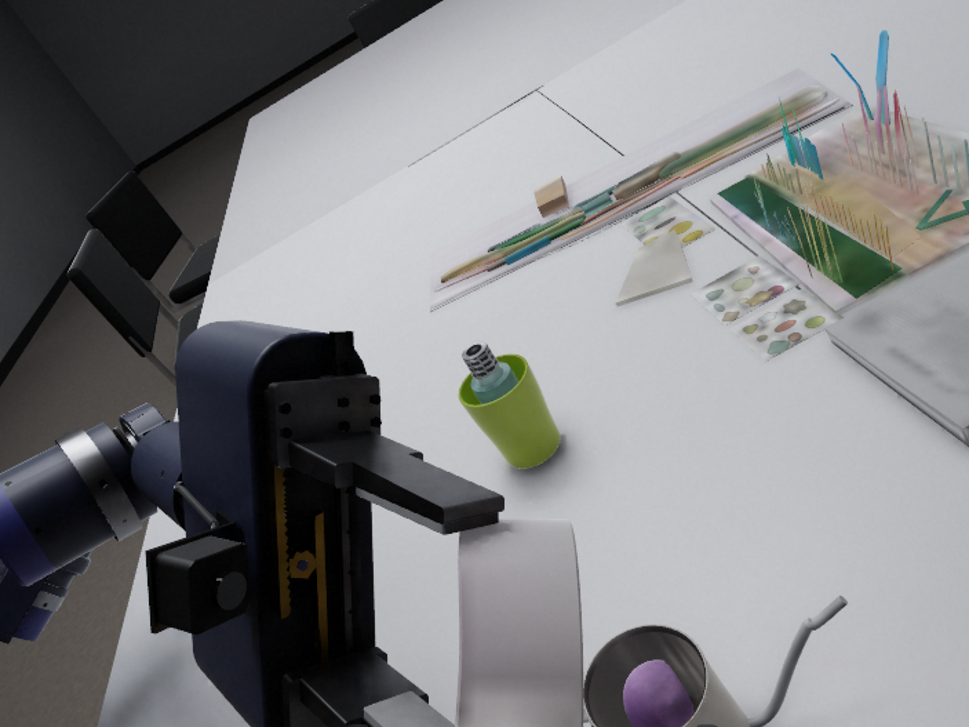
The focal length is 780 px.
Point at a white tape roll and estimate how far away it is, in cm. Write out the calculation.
Position in the image: (539, 658)
Endpoints: (459, 649), (583, 649)
Size in the image = 583 - 459 = 124 px
Real size ≈ 2.8 cm
Distance = focal length × real size / size in the image = 780 × 2.8 / 124 = 17.6 cm
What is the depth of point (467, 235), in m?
1.246
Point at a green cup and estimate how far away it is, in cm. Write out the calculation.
Position in the image: (525, 435)
Endpoints: (483, 432), (543, 394)
Size in the image = √((543 - 483)² + (432 - 394)²) = 71 px
Real size ≈ 6.5 cm
Distance = focal length × real size / size in the image = 780 × 6.5 / 71 = 71.4 cm
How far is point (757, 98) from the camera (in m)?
1.116
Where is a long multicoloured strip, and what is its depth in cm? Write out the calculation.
Position in the image: (619, 182)
Endpoints: (430, 285), (825, 86)
Size in the image = √((825 - 430)² + (285 - 86)²) = 442 px
Real size ≈ 59.2 cm
Distance = focal length × real size / size in the image = 780 × 59.2 / 442 = 104.5 cm
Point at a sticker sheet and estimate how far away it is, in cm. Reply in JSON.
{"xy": [641, 226], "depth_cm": 99.5}
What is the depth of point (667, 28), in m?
1.556
